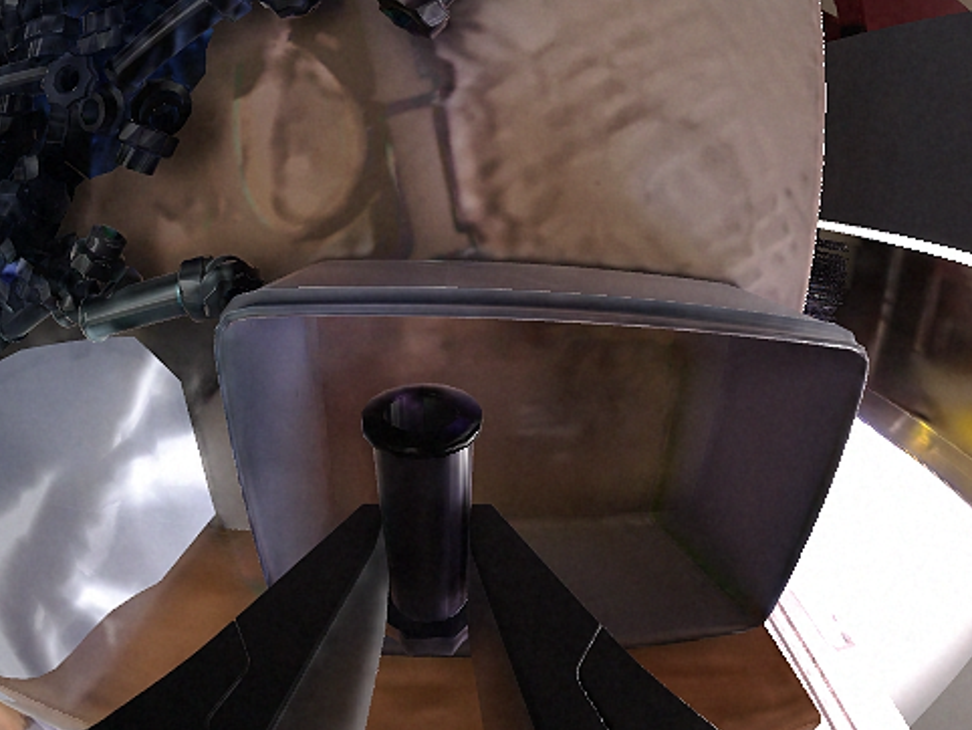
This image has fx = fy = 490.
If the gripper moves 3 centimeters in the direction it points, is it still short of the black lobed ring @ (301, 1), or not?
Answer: yes
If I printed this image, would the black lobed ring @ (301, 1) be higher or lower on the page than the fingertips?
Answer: higher
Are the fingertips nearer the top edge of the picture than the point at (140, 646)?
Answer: yes
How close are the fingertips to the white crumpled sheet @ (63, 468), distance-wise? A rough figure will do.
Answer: 12 centimeters
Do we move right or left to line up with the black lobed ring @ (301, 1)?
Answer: left
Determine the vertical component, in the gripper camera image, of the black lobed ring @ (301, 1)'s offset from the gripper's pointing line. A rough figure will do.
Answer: up: 11 centimeters
